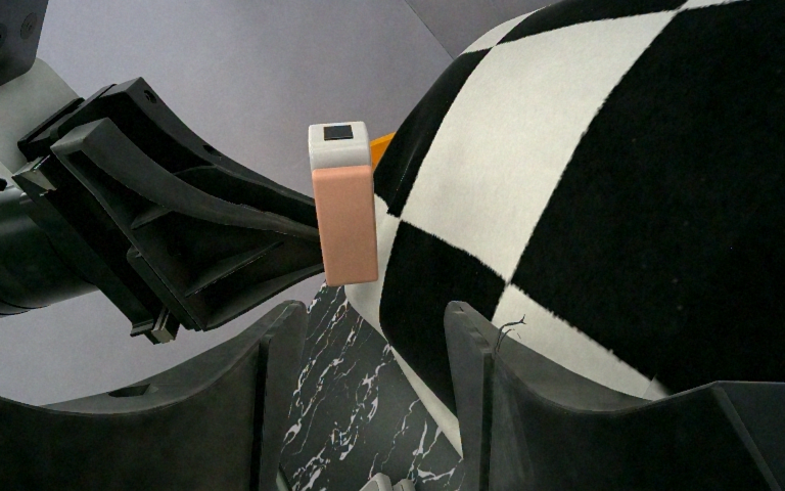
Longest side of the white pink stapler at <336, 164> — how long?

7.1 cm.

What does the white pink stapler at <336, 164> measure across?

2.4 cm.

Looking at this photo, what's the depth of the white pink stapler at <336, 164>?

17.0 cm.

